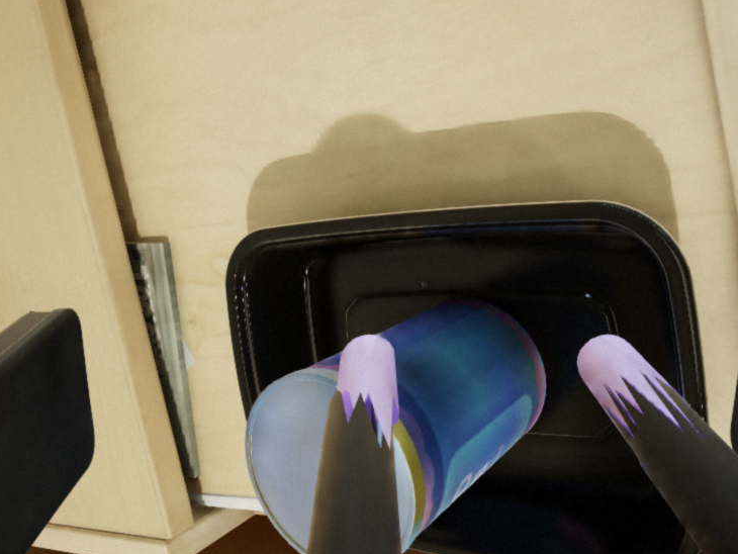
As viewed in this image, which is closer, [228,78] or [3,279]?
[228,78]

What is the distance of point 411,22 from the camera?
338mm

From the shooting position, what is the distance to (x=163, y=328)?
0.468m

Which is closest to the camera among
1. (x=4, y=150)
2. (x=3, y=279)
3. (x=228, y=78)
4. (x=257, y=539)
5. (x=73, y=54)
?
(x=228, y=78)

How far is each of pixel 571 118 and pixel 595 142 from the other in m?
0.014

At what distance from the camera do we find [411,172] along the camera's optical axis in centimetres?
35.3

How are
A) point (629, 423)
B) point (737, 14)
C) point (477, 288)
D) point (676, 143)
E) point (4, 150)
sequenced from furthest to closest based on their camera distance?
1. point (4, 150)
2. point (477, 288)
3. point (676, 143)
4. point (737, 14)
5. point (629, 423)

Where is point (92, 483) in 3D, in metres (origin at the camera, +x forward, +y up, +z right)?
(0.490, -0.134, -0.180)

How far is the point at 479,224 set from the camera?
0.295 meters

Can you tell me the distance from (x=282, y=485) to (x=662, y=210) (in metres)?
0.179

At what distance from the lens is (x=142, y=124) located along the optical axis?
1.476 ft

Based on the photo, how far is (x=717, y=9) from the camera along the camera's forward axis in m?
0.265

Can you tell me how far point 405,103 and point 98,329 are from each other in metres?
0.235

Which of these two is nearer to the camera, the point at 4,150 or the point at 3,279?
the point at 4,150

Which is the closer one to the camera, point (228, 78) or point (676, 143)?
point (676, 143)

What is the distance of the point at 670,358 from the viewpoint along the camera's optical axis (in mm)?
302

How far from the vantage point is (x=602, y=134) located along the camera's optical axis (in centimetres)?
30.1

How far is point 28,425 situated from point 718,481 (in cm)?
7.5

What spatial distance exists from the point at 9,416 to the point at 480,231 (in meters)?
0.248

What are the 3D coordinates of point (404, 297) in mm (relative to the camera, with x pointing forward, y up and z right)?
(365, -10, 17)

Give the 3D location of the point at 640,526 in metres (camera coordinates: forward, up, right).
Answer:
(0.303, -0.100, 0.109)

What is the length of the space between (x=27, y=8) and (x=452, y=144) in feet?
0.864

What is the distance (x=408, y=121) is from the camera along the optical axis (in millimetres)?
349
